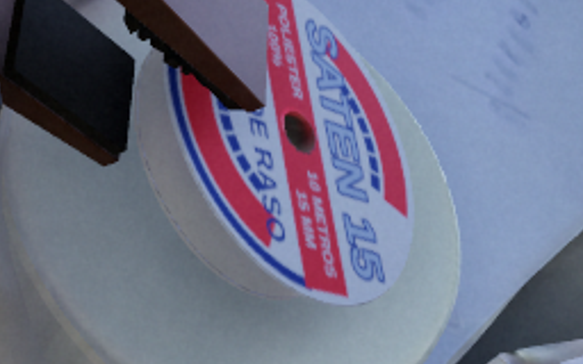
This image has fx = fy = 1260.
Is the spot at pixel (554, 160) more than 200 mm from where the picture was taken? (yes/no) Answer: yes
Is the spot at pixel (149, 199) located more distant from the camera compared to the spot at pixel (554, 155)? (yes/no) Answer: no
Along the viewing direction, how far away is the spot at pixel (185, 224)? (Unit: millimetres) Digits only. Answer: 264
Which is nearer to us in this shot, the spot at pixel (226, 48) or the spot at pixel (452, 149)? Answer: spot at pixel (226, 48)
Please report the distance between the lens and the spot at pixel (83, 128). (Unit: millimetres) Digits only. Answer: 260
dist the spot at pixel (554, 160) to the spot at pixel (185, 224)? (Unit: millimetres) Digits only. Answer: 172
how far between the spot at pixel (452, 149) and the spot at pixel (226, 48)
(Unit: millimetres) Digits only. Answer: 155
